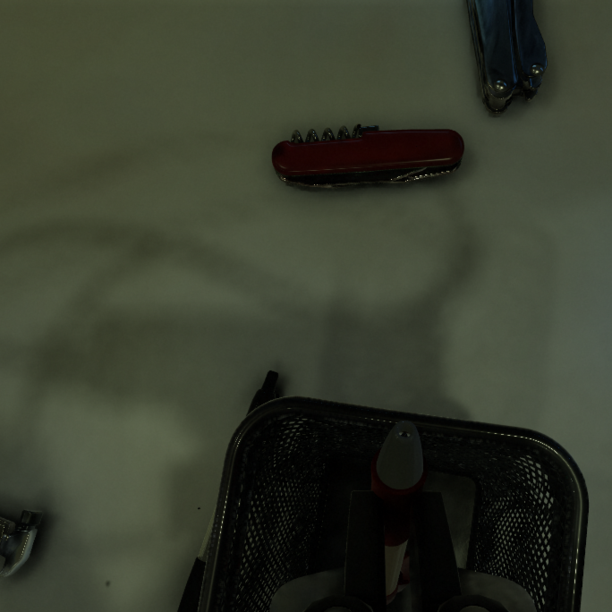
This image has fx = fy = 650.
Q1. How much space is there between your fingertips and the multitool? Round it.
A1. Approximately 26 cm.

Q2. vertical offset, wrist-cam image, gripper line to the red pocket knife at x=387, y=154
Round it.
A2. Around 8 cm up, I think.

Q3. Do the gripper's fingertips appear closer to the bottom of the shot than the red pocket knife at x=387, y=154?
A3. Yes.

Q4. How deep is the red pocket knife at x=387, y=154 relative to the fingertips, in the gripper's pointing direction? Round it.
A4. 19 cm from the fingertips.

